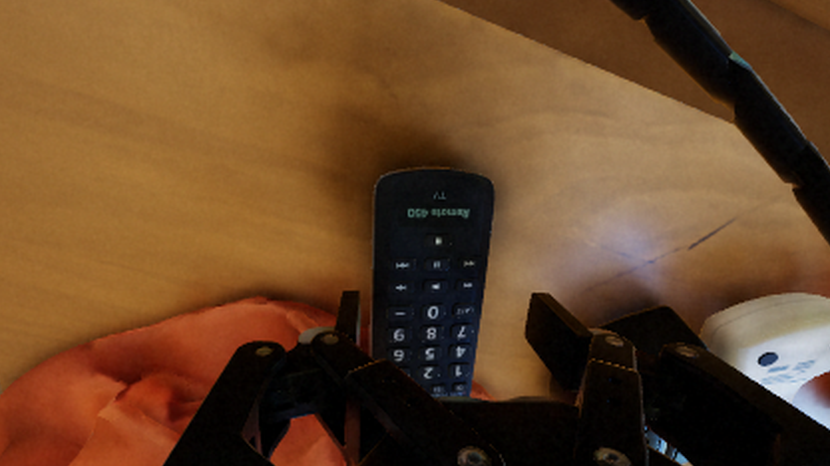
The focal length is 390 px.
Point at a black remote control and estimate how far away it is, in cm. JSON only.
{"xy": [440, 347], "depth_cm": 18.0}
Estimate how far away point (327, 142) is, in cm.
16.1
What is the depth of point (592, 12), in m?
0.33
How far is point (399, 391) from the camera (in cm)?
8.9
